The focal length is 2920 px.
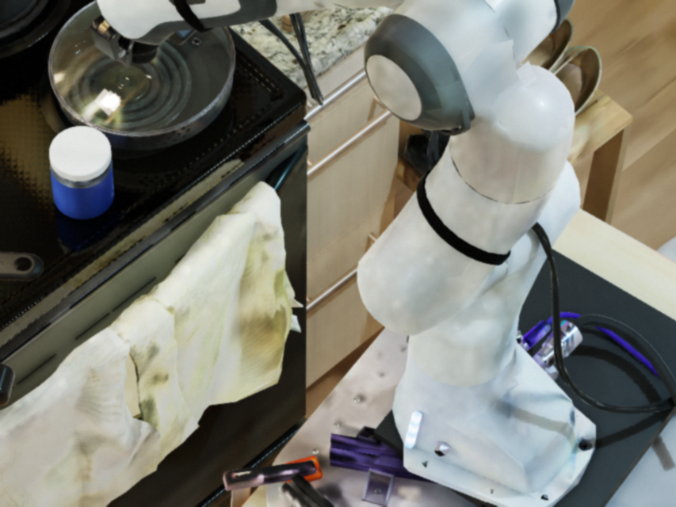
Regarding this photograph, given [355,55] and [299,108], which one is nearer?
[299,108]

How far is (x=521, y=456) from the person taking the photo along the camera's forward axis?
3.065 m

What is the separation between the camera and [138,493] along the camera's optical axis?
3573 millimetres

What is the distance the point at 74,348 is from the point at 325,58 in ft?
1.489

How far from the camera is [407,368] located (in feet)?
10.153

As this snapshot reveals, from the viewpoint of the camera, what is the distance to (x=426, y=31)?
2558 millimetres

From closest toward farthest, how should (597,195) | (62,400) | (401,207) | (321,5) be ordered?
(321,5) → (62,400) → (597,195) → (401,207)

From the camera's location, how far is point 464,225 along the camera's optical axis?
2.758 m

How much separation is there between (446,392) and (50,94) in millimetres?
574

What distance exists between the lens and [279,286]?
3343 mm

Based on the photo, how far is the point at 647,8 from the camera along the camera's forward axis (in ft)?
14.743

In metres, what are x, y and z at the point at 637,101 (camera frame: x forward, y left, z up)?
(4.394, -0.451, 0.230)

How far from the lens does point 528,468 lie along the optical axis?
3.071 metres

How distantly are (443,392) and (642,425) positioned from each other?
0.835 ft

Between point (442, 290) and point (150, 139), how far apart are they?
0.487 metres

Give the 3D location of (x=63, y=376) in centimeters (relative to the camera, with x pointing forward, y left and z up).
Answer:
(311.3, 29.2, -13.1)

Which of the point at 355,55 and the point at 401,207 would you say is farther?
the point at 401,207
